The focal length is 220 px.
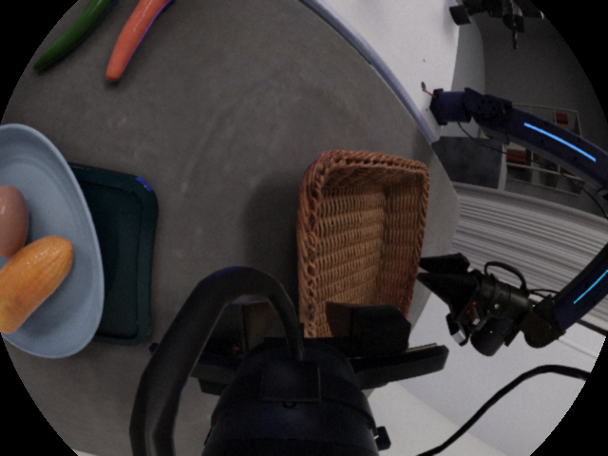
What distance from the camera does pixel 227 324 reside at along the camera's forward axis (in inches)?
4.28

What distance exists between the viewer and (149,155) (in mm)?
140

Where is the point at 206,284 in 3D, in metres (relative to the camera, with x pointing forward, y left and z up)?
(0.039, 0.019, -0.011)

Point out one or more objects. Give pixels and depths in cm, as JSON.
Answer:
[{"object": "red orange vegetable", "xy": [116, 70], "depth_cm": 9.2}, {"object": "orange corn cob", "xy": [57, 265], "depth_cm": 7.9}]

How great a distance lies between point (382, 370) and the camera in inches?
3.53

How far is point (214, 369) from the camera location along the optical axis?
9.0 cm

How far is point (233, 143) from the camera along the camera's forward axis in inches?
6.94

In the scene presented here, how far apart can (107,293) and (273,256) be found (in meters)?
0.170

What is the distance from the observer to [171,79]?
130mm

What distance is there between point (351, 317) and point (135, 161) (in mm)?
191

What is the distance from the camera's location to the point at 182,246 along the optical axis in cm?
17.3

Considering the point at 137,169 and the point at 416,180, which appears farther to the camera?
the point at 416,180

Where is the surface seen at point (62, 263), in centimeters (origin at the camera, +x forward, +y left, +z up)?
(8.3, 16.3, -2.4)

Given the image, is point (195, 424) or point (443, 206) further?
point (443, 206)

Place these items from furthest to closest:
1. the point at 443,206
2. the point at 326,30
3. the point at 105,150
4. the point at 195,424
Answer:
the point at 443,206, the point at 195,424, the point at 326,30, the point at 105,150

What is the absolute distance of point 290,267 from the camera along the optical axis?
241mm

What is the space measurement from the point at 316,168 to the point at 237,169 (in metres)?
0.075

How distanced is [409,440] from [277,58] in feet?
3.538
